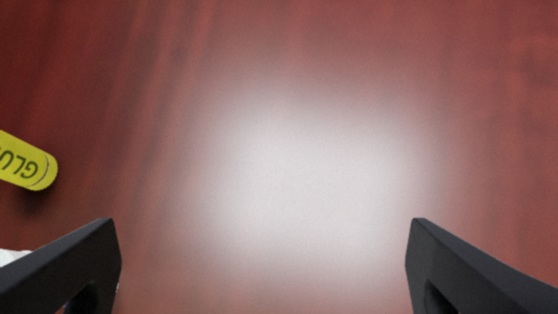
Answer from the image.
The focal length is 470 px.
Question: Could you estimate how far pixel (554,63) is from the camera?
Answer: Its depth is about 27.8 centimeters.

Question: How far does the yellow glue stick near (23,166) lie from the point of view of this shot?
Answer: Roughly 27.1 centimeters.

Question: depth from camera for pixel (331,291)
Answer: 25.8 centimeters or so.

